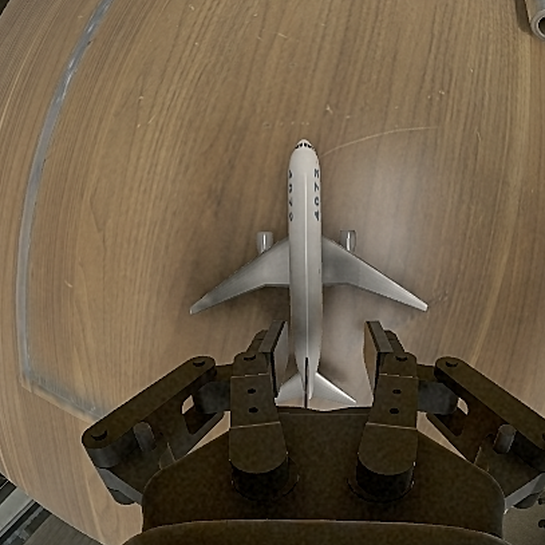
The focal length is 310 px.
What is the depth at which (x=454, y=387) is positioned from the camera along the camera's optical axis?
0.09 metres

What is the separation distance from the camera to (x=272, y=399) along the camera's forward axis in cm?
7.9

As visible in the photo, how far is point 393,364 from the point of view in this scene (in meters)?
0.10

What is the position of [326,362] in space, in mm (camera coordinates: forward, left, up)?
(178, -31, -53)

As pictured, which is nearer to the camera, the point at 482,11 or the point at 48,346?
the point at 482,11

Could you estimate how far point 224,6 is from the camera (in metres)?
0.17

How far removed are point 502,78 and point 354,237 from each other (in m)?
0.16

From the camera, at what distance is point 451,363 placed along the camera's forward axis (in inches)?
3.65

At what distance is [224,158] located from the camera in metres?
0.18

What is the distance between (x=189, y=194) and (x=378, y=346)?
0.14 meters

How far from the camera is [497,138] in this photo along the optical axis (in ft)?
0.49

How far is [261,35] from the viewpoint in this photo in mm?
170

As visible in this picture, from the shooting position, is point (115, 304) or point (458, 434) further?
point (115, 304)

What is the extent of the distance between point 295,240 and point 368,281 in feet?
0.14

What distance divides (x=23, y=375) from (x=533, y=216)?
1.430 feet

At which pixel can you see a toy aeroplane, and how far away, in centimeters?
(296, 259), 15.4 centimeters

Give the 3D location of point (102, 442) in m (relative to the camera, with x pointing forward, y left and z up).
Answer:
(0.068, 0.048, -0.044)

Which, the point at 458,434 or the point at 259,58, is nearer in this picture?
the point at 458,434
